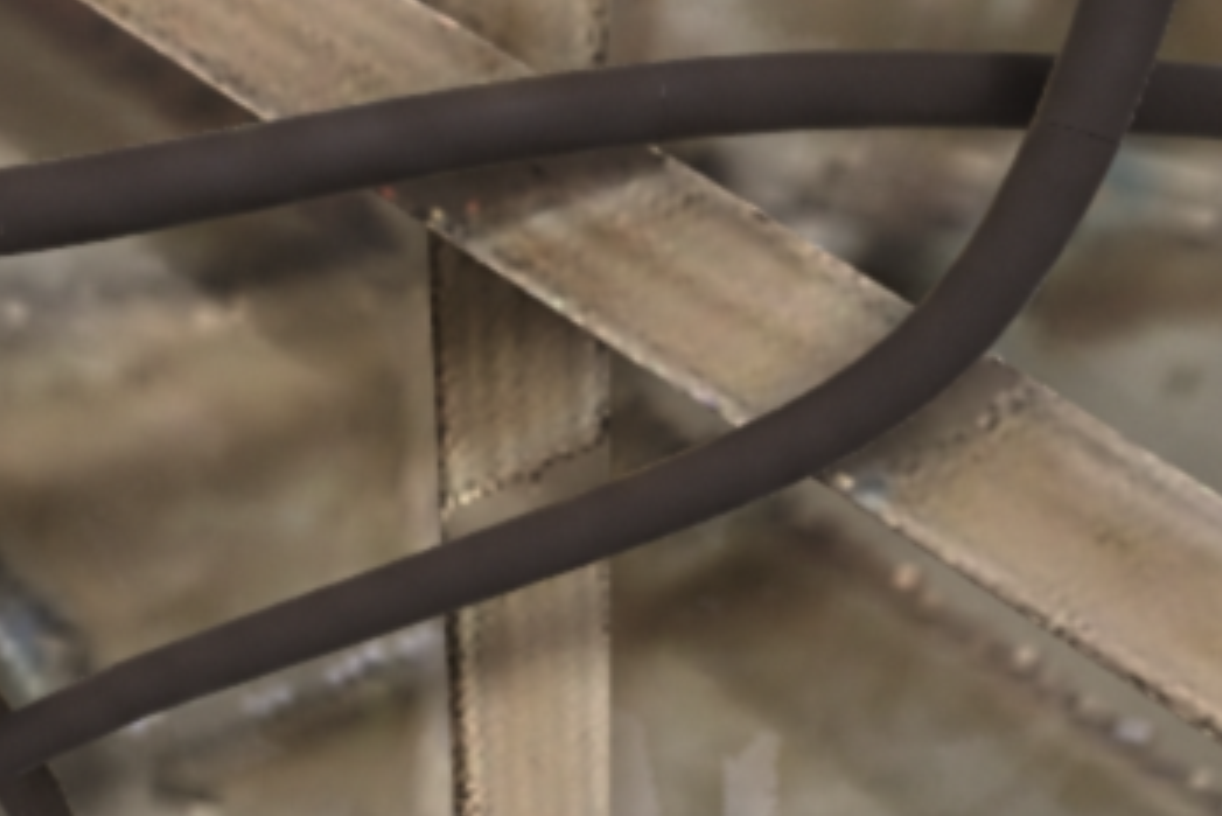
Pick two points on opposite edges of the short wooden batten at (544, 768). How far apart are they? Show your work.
Real span: about 2.1 cm
Edge pixels: (452, 768), (608, 768)
Span in the image = 608 - 452 = 156 px
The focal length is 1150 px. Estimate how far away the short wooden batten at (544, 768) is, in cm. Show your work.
Distance = focal length * real span / span in the image = 1150 * 2.1 / 156 = 15.5 cm
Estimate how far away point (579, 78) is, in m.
0.102
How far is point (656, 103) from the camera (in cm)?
10.3
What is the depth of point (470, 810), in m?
0.158
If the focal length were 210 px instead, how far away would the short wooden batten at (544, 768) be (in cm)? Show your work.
Distance = focal length * real span / span in the image = 210 * 2.1 / 156 = 2.8 cm
